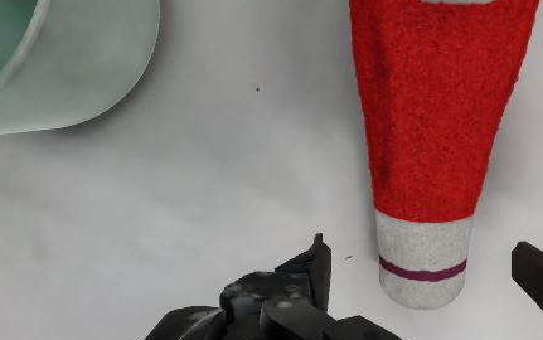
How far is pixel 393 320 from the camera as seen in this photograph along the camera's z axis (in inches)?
8.17

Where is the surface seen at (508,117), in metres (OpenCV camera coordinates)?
(0.114, -0.025, 0.186)

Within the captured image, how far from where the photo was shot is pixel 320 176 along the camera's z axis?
207 mm

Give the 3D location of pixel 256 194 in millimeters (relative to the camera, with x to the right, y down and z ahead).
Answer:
(-3, 13, 214)

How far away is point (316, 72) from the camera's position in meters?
0.202

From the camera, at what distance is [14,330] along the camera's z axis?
0.247 m

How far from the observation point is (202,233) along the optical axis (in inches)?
8.74

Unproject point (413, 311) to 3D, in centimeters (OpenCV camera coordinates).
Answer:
(7.5, 7.2, 20.5)

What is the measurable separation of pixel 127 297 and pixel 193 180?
0.069 meters

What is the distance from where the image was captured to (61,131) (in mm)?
230

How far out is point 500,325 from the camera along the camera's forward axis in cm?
19.7

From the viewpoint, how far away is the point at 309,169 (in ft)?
0.682

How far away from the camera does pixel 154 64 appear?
21.7cm

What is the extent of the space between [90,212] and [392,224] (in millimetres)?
148
